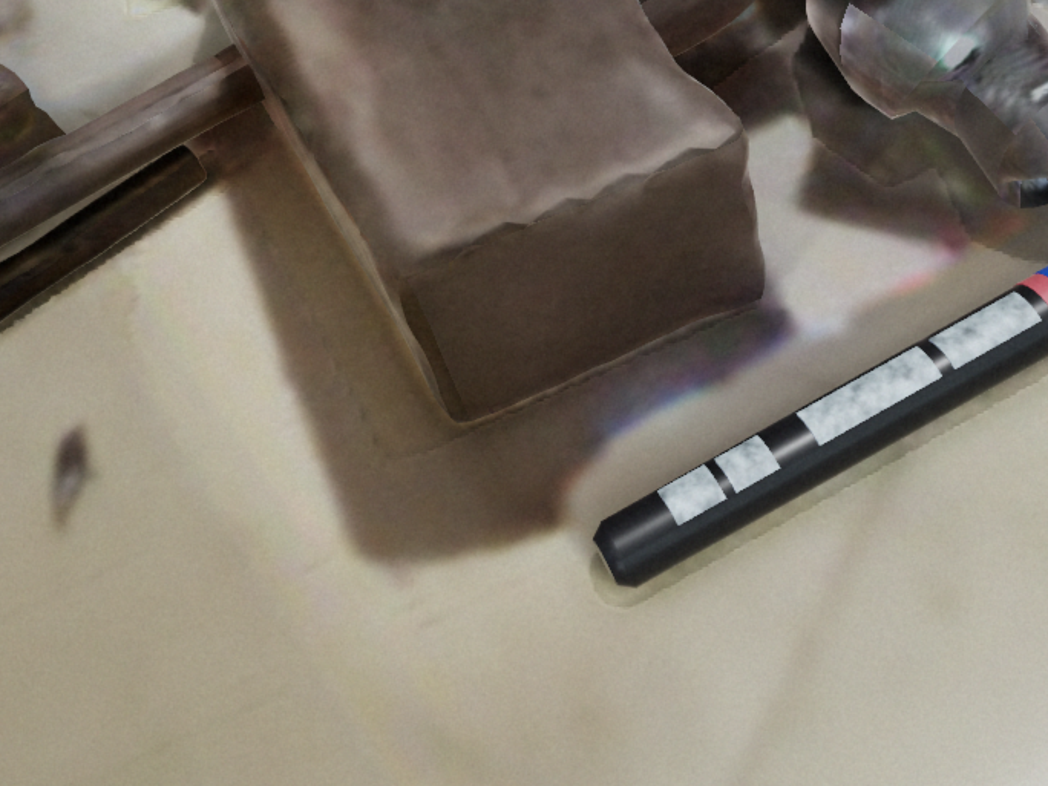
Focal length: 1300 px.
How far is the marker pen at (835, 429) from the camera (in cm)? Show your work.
Real size ≈ 1.5 cm
Edges: (817, 398), (856, 465)
Apparent size = √((856 - 817)² + (465 - 398)²) = 78 px
Distance = focal length · real size / apparent size = 1300 · 1.5 / 78 = 25.0 cm
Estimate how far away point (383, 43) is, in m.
0.280
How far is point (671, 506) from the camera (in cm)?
24.8
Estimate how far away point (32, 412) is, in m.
0.303
